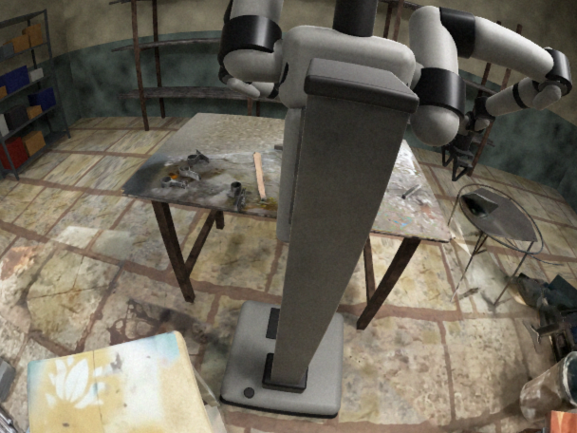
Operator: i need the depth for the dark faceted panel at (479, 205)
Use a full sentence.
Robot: In this image, the depth of the dark faceted panel at (479, 205) is roughly 122.3 centimeters.
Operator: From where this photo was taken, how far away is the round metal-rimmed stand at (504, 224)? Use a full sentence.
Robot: The round metal-rimmed stand at (504, 224) is at a depth of 120.5 centimeters.
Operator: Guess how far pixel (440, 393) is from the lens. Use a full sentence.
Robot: Along the camera's viewing axis, pixel (440, 393) is 103.6 centimeters out.
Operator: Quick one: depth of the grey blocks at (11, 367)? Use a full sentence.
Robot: The distance between the lens and the grey blocks at (11, 367) is 76.3 centimeters.
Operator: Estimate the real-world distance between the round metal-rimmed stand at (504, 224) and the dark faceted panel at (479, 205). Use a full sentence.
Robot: The vector from the round metal-rimmed stand at (504, 224) to the dark faceted panel at (479, 205) has a length of 21.2 centimeters.
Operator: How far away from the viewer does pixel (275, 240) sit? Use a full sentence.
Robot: From where the picture was taken, pixel (275, 240) is about 176.1 centimeters away.
